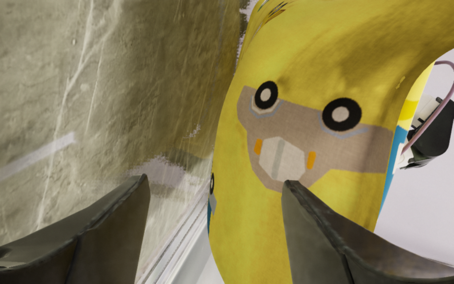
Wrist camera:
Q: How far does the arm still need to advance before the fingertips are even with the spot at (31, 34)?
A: The approach-axis offset between the TCP and the spot at (31, 34) is 6.9 centimeters.
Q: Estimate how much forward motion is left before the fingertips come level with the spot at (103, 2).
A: The remaining forward travel before the fingers are even with the spot at (103, 2) is 12.6 centimeters.
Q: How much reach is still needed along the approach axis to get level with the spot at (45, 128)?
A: The forward distance from the fingertips along the approach axis to the spot at (45, 128) is 5.3 centimeters.
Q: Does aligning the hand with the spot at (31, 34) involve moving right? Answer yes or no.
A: no
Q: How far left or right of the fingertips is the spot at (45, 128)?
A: The side-to-side move that centers the gripper on the spot at (45, 128) is 9.0 centimeters left.
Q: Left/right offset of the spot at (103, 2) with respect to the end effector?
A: The TCP must translate sideways to align with the spot at (103, 2), by 6.8 centimeters left.
